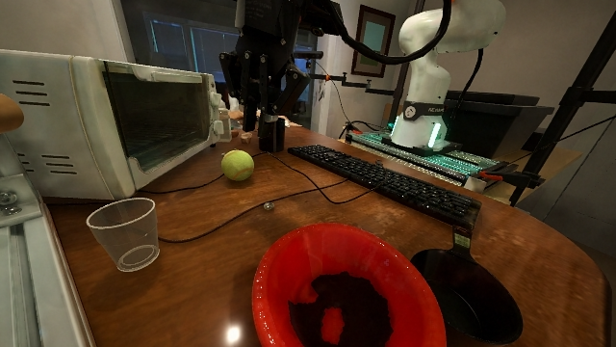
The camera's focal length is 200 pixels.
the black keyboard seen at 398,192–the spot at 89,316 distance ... 43 cm
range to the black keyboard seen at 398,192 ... 38 cm
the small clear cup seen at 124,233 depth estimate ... 18 cm
